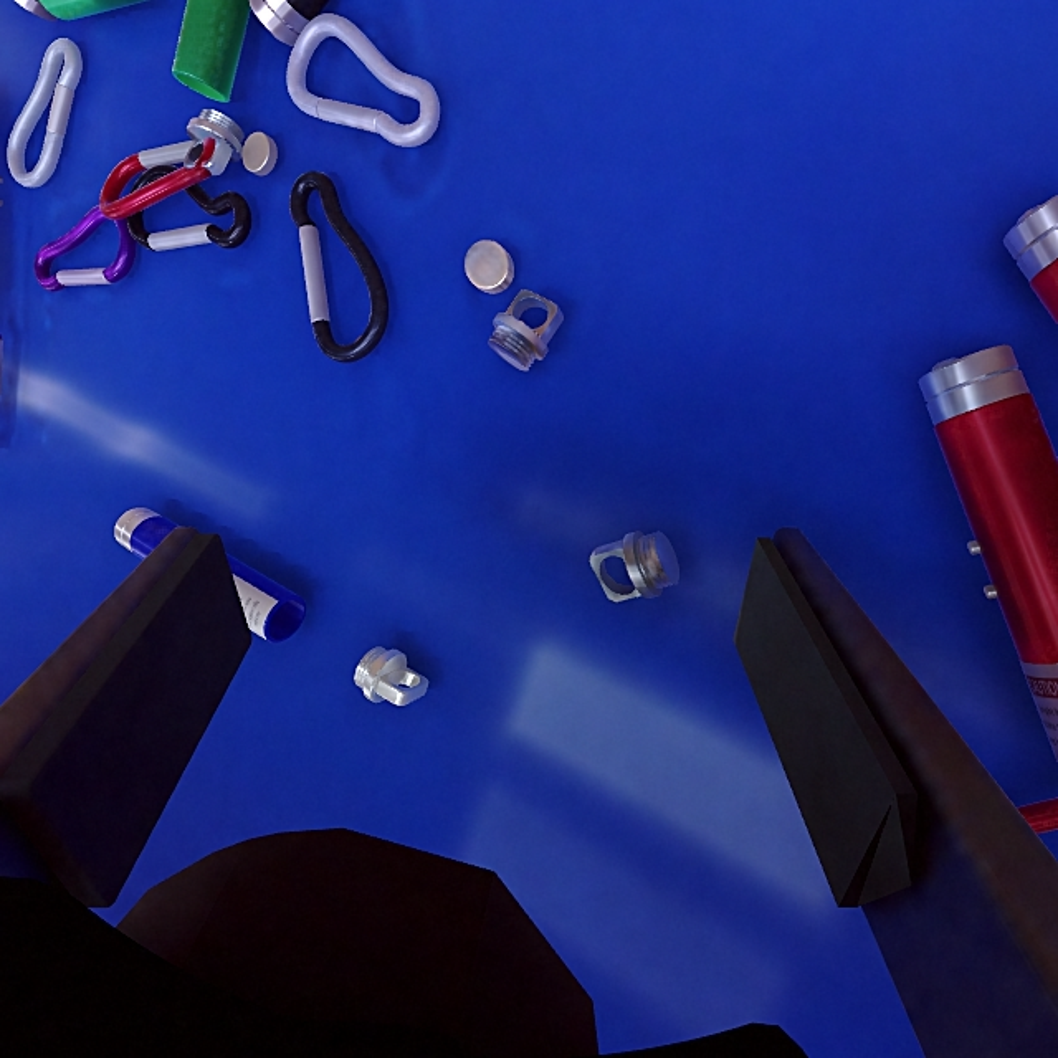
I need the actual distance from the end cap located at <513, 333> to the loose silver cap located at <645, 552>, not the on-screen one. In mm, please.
49
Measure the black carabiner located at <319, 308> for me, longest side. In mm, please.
45
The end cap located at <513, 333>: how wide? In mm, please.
12
